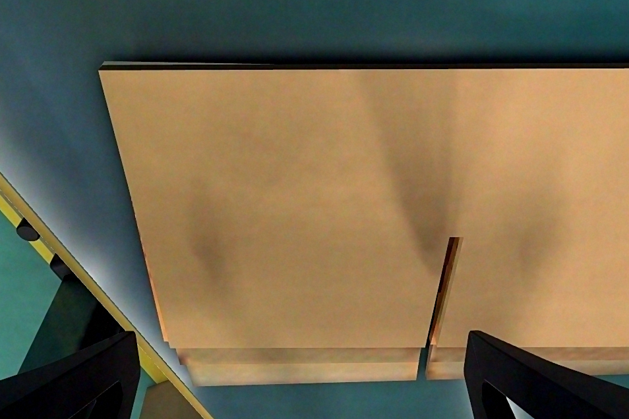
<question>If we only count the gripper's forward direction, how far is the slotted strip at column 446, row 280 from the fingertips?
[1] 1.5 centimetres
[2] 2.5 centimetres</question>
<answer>2</answer>
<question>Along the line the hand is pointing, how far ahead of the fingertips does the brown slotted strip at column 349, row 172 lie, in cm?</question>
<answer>1.0 centimetres</answer>
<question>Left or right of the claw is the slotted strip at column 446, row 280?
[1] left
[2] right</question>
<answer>2</answer>
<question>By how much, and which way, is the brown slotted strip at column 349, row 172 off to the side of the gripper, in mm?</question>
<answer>12 millimetres right</answer>
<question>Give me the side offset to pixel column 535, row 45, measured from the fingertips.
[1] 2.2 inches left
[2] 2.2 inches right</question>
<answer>2</answer>
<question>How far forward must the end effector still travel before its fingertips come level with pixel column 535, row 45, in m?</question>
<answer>0.015 metres</answer>
